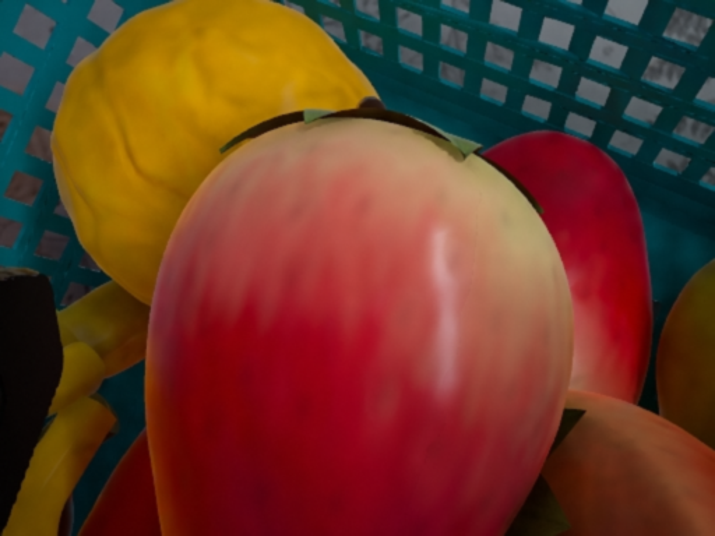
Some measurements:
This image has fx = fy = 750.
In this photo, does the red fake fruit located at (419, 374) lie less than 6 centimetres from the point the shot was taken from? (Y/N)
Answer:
N
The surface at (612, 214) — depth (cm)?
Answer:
It's 14.8 centimetres away.
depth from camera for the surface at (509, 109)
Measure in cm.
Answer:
Approximately 17.6 centimetres.
